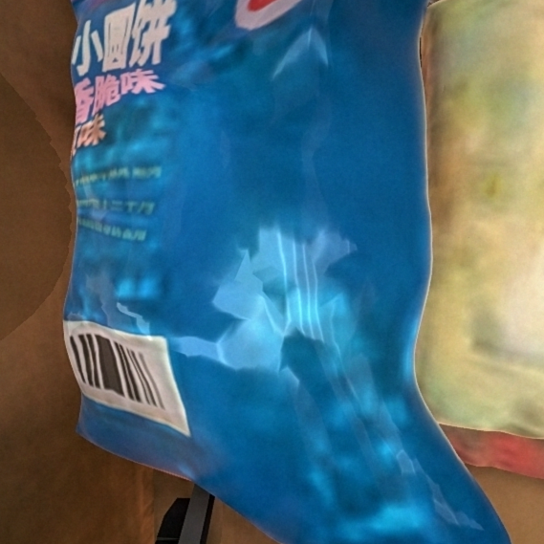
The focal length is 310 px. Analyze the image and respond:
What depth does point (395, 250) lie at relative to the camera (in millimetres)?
64

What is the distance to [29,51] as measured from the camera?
0.099 metres

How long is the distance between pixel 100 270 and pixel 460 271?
95 millimetres

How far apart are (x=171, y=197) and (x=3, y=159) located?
0.229ft

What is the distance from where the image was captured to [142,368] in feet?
0.227

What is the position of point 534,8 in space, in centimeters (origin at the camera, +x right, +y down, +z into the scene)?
(6.5, -6.6, 7.6)

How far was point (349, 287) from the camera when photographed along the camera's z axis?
62 millimetres

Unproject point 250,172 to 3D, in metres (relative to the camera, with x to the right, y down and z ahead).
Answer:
(-0.004, -0.019, 0.059)

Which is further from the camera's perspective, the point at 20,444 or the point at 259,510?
the point at 20,444

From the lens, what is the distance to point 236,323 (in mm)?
63

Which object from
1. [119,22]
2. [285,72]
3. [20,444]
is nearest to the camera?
[285,72]

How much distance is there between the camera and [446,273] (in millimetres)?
90

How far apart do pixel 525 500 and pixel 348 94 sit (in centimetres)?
14.0

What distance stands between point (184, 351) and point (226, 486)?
0.033m

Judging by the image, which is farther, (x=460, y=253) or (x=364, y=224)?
(x=460, y=253)

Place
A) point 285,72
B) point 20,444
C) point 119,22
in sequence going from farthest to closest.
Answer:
point 20,444 → point 119,22 → point 285,72

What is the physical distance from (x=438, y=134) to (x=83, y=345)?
11.7 cm

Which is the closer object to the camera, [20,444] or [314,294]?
[314,294]

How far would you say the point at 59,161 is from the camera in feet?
0.358

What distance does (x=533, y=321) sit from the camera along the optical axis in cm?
8.1

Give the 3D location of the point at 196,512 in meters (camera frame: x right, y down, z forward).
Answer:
(-0.020, 0.062, 0.082)

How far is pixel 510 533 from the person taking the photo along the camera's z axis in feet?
0.363

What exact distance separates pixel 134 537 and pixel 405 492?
15.0 centimetres
